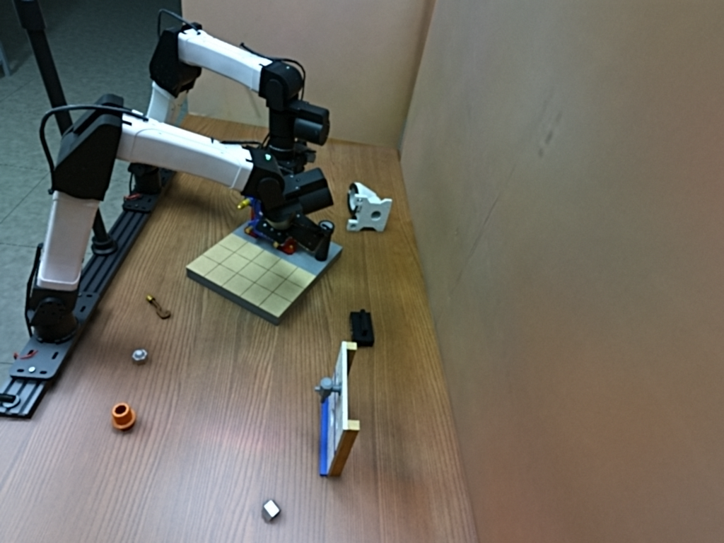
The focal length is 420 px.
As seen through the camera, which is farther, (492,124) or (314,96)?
(314,96)

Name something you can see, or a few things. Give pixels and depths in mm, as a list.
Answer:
- black block [362, 333]: 932 mm
- white bracketed housing [364, 198]: 1182 mm
- rectangular board [259, 278]: 988 mm
- coupling [123, 418]: 692 mm

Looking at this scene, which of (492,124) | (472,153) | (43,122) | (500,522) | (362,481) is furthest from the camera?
(472,153)

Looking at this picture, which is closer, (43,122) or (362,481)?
(43,122)

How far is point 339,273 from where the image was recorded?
3.621 ft

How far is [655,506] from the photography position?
0.39 metres

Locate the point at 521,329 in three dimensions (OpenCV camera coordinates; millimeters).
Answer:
(242, 89, 641)

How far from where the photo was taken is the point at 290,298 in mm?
963

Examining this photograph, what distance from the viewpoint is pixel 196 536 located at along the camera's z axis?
24.88 inches

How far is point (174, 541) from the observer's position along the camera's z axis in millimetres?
623

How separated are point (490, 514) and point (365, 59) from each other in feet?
4.59

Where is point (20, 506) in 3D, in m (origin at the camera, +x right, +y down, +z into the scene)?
(-0.498, 0.343, 0.617)

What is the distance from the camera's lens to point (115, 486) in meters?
0.66

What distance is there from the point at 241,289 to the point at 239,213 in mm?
329

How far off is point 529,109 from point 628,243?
0.34 meters

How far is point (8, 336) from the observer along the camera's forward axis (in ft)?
5.18

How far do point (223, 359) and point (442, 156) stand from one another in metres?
0.73

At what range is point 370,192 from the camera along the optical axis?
49.82 inches
